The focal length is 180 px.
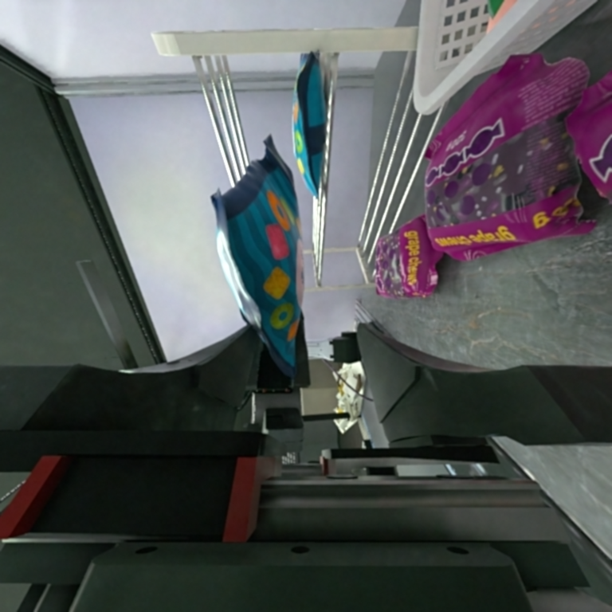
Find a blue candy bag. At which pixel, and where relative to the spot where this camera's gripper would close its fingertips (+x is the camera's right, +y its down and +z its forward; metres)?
(310, 165), offset (0.007, -0.240, 0.154)

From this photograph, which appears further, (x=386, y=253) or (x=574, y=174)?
(x=386, y=253)

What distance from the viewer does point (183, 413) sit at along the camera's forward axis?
0.229ft

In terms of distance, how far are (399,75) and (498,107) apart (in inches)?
16.89

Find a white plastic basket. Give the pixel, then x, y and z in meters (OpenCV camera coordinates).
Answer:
[432,84], at (0.142, -0.250, 0.207)

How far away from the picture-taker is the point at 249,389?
8.32 inches

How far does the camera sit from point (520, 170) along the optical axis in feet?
0.479

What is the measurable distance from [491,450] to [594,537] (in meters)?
0.260

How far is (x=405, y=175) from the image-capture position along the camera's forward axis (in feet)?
1.335

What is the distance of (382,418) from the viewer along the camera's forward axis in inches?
4.32

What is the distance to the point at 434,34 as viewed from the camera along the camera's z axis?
19.7cm

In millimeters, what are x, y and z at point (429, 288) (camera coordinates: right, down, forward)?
(204, -28, 303)

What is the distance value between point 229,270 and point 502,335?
0.317 metres

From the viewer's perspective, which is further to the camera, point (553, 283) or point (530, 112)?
point (553, 283)

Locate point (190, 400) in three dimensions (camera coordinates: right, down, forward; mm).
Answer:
(-46, 38, 74)

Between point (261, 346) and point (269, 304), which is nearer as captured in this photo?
point (269, 304)

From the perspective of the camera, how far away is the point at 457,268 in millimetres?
286

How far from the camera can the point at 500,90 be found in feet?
0.511

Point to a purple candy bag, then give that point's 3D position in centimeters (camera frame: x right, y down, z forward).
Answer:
[476,202], at (16.9, -10.2, 18.2)

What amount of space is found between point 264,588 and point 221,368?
0.085 metres
